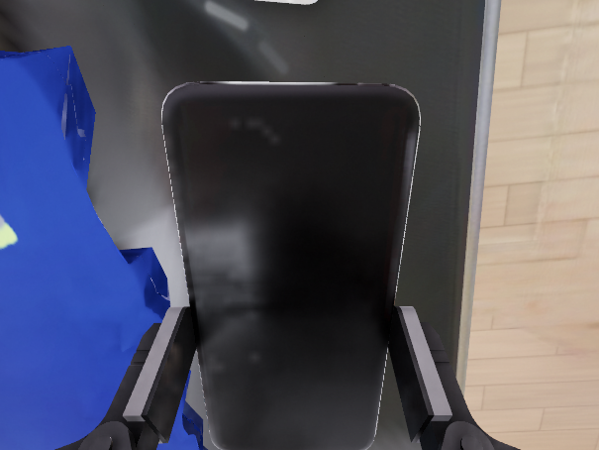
is the spot at 30,189 closer than 30 centimeters to the camera

Yes.

How much more distant from the viewpoint is the spot at 285,385 than the black rectangular slab at 255,163? Answer in centimetres. Leave out the unit.

3.8

Give me the direct distance from the spot at 30,189 to the black rectangular slab at 255,163. Answer in centimetres. Leave out the unit.

19.4

Of the spot at 206,292 and the spot at 36,388, is the latter farther from the camera?

Yes.

The spot at 46,422 or the spot at 20,93: which one is farther away from the camera?

spot at 46,422

The spot at 204,295 is how far from the camera? Answer in centimetres. Leave out the unit.

11.0

